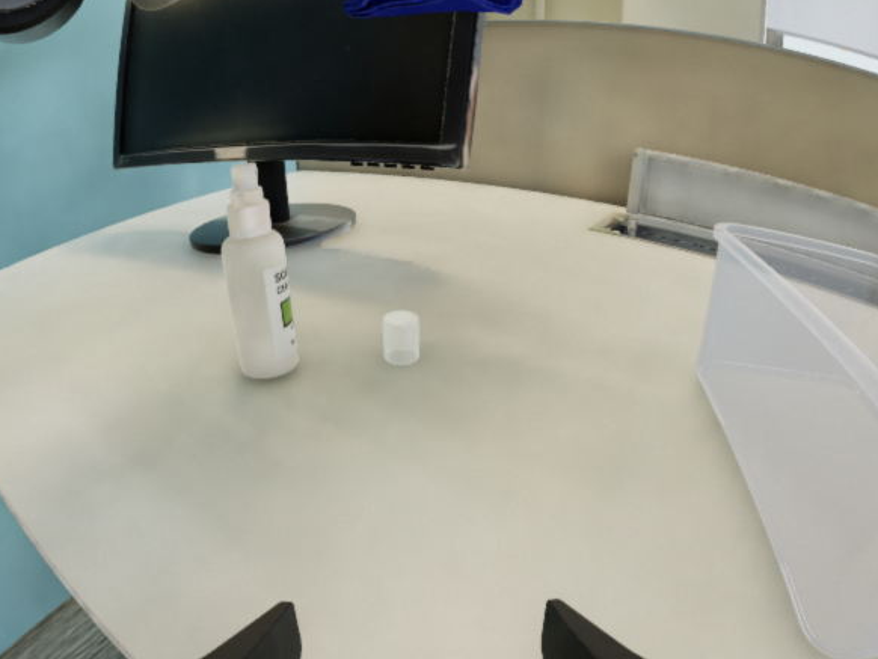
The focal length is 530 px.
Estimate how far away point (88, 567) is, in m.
0.177
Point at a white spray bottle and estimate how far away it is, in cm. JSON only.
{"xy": [261, 257], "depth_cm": 26.3}
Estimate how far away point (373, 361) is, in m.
0.321
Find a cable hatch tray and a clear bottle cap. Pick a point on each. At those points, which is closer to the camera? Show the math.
Cable hatch tray: pixel (617, 219), depth ≈ 66.2 cm
Clear bottle cap: pixel (399, 352), depth ≈ 31.1 cm
Depths: 31.1 < 66.2
Closer: clear bottle cap
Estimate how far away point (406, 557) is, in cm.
19.5
